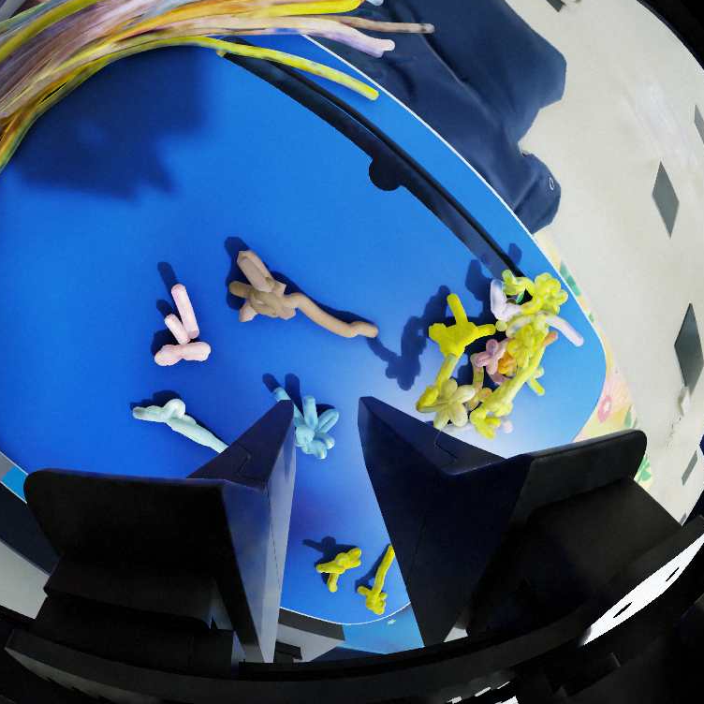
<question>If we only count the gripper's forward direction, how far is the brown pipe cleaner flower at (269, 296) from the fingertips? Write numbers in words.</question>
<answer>nine centimetres</answer>
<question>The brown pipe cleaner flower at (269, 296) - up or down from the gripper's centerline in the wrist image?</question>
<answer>up</answer>
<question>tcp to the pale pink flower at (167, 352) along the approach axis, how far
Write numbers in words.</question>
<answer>ten centimetres</answer>
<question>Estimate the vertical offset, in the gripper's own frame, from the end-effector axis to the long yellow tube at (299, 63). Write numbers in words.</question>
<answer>up: sixteen centimetres</answer>
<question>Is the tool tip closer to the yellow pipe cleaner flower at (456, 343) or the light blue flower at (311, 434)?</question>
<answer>the light blue flower</answer>
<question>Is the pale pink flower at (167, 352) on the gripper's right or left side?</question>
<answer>left</answer>
